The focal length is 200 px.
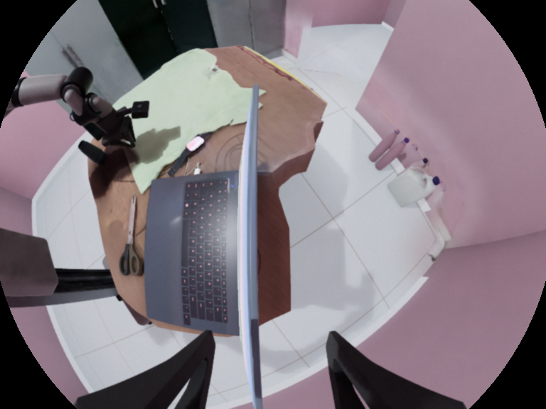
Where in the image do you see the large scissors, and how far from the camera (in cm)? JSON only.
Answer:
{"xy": [130, 257], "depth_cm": 36.1}

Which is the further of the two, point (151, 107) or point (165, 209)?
point (151, 107)

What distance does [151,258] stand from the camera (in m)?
0.35

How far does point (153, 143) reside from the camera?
0.46m

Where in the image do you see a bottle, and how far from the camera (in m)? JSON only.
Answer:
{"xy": [383, 160], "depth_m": 1.055}

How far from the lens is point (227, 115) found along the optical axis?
0.45 metres

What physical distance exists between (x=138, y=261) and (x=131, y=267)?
3.0cm

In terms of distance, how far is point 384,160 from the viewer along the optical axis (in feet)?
3.43

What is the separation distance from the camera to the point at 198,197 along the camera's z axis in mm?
375

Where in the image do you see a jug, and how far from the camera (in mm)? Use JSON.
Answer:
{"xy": [418, 182], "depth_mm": 858}

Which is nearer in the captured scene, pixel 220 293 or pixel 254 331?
pixel 254 331

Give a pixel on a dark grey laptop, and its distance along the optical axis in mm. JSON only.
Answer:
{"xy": [211, 240], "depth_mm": 351}

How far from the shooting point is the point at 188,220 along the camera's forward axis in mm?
365

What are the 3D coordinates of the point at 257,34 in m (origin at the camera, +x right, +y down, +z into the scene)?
(-0.124, -1.321, 1.107)

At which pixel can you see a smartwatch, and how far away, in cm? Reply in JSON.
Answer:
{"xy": [190, 148], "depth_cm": 42.1}

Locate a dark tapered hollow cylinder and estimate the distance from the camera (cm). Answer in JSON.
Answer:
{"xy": [92, 153], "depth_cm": 39.4}

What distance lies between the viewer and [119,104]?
51.2 centimetres

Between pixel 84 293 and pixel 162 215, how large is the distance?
1.943ft

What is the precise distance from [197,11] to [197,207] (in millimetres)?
1293

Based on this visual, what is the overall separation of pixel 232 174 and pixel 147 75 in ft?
4.13

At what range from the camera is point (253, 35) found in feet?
3.63

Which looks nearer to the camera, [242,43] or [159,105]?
[159,105]

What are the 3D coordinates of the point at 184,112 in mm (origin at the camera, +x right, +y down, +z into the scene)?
(-256, -266, 482)
